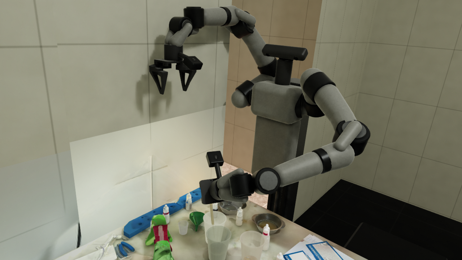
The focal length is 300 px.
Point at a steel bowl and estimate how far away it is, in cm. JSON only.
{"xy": [274, 222], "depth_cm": 102.5}
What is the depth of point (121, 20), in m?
0.856
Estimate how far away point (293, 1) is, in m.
2.400
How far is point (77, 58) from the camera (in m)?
0.792
